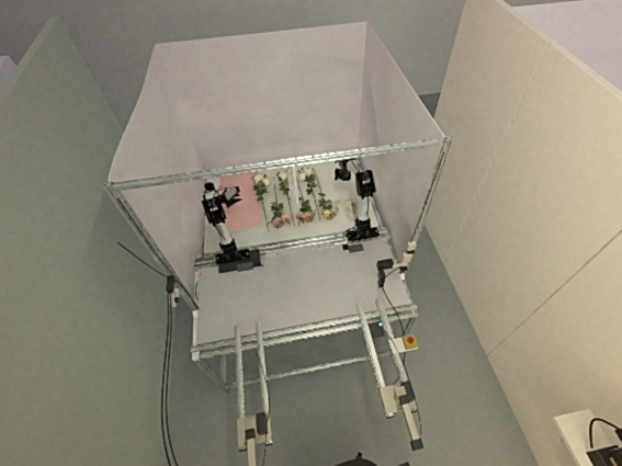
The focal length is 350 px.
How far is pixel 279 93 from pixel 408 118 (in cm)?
94.1

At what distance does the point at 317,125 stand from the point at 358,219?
0.803 meters

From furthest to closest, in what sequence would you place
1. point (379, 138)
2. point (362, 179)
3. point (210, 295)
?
point (379, 138) → point (210, 295) → point (362, 179)

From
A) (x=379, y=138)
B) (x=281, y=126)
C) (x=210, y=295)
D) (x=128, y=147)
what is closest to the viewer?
(x=128, y=147)

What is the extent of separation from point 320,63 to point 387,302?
4.784 ft

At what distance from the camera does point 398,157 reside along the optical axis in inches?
72.41

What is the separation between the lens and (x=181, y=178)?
1203 mm

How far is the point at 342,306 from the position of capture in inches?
74.90

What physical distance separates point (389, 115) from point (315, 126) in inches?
28.13

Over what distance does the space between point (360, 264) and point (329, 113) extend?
106.8cm

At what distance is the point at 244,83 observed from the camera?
6.958 feet

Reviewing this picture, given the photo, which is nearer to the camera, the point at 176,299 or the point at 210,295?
the point at 176,299

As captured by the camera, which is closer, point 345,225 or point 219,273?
point 219,273

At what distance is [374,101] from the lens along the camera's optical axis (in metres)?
2.076

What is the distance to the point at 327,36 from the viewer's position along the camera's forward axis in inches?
78.38

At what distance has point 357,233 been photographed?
2156 millimetres

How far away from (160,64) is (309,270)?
138.4 centimetres

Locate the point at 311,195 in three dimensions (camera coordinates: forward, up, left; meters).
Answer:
(2.426, 0.258, -0.001)

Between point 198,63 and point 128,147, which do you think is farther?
point 198,63

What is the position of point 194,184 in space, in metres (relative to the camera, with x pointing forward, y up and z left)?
(2.262, 0.307, 0.738)

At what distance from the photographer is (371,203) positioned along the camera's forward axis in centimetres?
238.7

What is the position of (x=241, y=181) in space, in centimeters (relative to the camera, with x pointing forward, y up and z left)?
(253.2, 36.9, 49.3)

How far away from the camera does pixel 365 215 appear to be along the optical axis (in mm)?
2022
